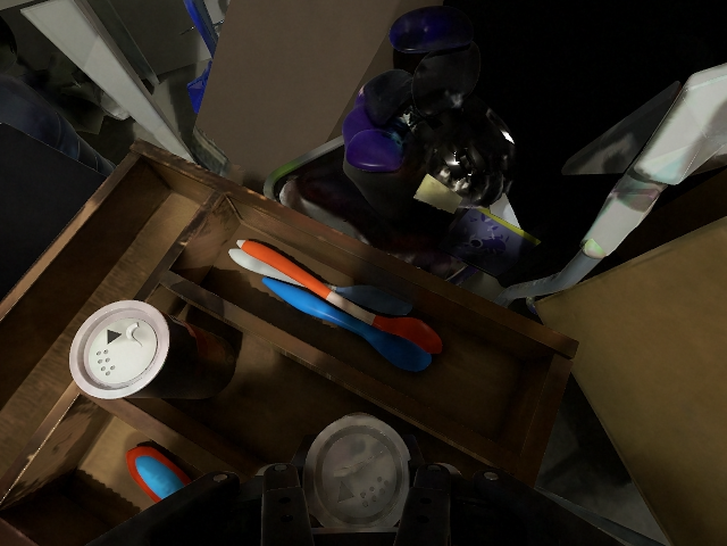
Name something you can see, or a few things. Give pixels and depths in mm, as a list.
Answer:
- dark jar (199, 349): 187 mm
- blue spoon (387, 300): 251 mm

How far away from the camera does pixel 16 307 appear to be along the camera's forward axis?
21.4cm

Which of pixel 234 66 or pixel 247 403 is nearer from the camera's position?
pixel 247 403

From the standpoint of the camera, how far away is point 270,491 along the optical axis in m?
0.10

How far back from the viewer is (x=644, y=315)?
1.167 feet

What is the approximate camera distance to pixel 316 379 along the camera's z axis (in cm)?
23.5

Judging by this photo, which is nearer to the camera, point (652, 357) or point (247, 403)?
point (247, 403)

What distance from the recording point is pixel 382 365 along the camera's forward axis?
0.24 meters

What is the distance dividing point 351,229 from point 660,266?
49.2 cm

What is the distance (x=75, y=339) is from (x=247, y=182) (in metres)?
0.94

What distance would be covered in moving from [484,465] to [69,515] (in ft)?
0.77

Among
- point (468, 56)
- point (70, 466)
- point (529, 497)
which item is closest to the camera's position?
point (529, 497)

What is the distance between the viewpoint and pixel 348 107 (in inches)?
32.74

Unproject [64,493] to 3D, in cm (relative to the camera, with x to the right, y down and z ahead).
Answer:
(-17.6, 13.0, 21.5)

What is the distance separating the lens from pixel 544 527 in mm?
96

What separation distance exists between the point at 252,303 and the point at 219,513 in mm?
151

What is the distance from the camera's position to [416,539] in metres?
0.08

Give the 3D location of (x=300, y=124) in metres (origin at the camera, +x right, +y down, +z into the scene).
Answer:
(-0.153, -0.361, 0.887)
